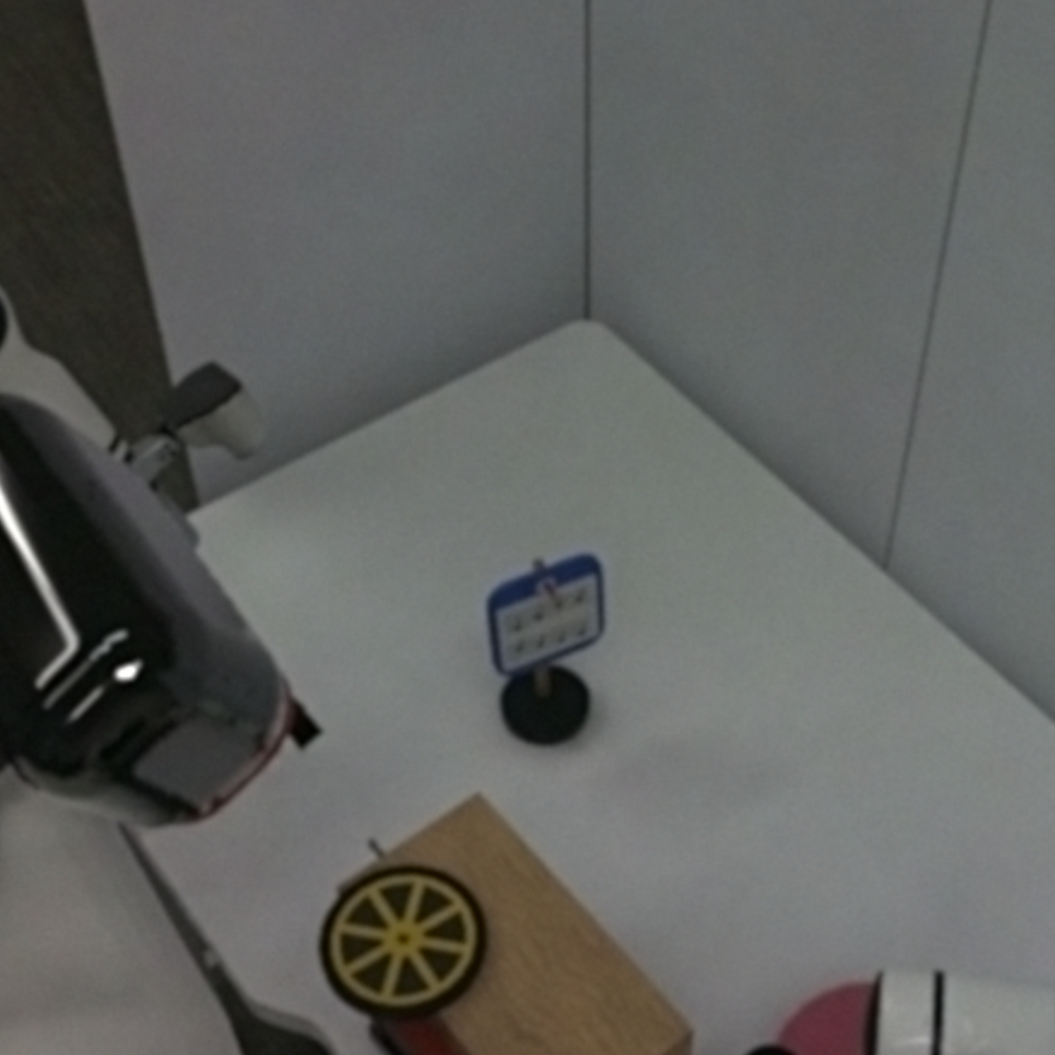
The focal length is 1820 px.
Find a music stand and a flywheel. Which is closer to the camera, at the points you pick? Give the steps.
Music stand: at (523, 706), depth ≈ 137.4 cm
Flywheel: at (413, 916), depth ≈ 104.5 cm
Depths: 104.5 < 137.4
Answer: flywheel
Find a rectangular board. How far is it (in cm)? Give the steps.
Pixel: (519, 610)
Edges: (489, 636), (604, 593)
Apparent size = √((604 - 489)² + (636 - 593)²) = 123 px
Real size ≈ 8.9 cm
Depth = focal length · real size / apparent size = 1820 · 8.9 / 123 = 131.7 cm
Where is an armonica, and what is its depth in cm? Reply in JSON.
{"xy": [552, 1005], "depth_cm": 101.5}
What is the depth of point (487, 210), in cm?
156.9
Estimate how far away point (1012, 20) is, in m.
1.11
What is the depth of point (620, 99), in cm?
151.9
